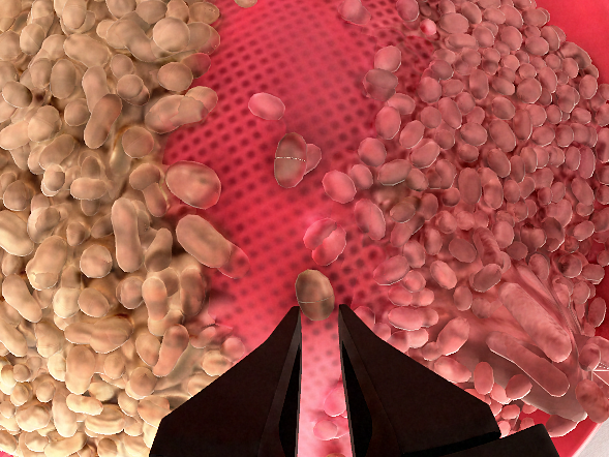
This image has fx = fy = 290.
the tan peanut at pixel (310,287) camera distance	100 mm
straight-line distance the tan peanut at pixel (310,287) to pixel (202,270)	45 mm
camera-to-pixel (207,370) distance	106 mm
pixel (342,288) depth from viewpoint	115 mm
